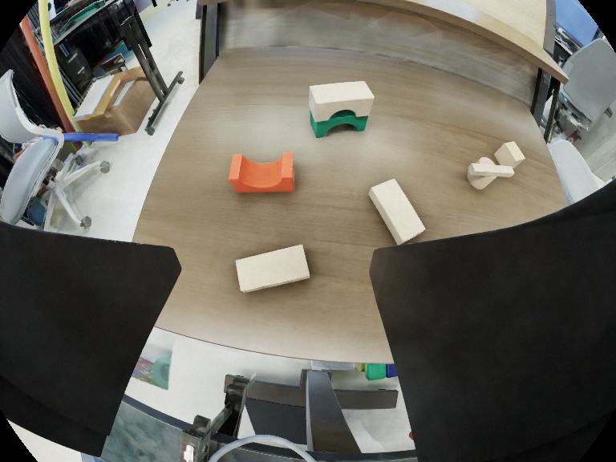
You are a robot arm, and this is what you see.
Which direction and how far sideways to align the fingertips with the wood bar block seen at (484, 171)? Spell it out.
twenty centimetres right

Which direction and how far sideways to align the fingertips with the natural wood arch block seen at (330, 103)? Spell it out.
four centimetres right

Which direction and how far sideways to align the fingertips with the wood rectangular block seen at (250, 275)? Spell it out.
three centimetres left

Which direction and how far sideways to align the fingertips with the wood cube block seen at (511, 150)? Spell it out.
twenty-nine centimetres right

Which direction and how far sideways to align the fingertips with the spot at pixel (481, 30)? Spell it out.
twenty-six centimetres right

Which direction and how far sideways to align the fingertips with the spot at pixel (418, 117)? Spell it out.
sixteen centimetres right

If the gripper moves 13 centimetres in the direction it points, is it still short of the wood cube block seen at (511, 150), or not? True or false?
true

